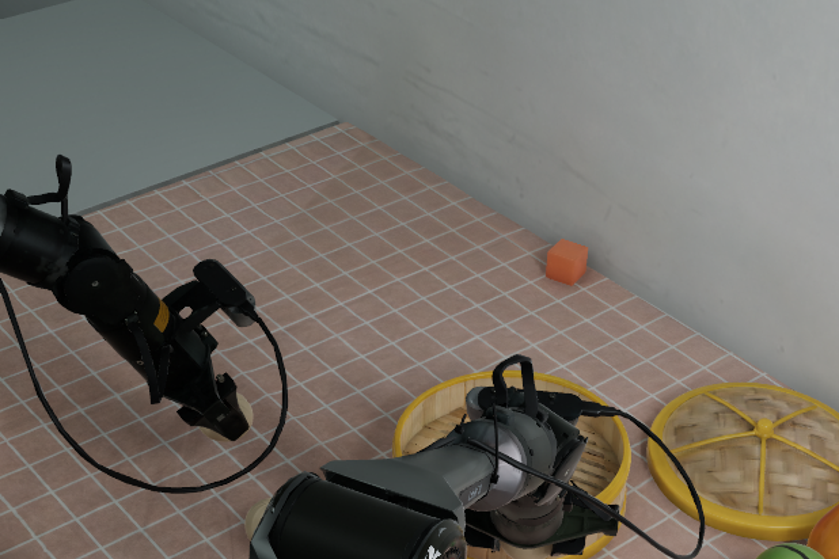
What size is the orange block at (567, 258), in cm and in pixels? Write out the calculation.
Real span ≈ 4.7 cm
Opposite edges: (560, 282), (573, 243)
Span in the image = √((573 - 560)² + (282 - 243)²) = 41 px
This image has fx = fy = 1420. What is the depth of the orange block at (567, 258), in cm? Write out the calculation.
Depth = focal length · real span / span in the image = 1420 · 4.7 / 41 = 162.8 cm
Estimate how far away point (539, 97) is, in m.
1.618
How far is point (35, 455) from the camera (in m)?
1.362
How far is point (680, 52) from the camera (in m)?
1.428
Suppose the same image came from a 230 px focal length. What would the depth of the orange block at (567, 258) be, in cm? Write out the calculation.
Depth = focal length · real span / span in the image = 230 · 4.7 / 41 = 26.4 cm
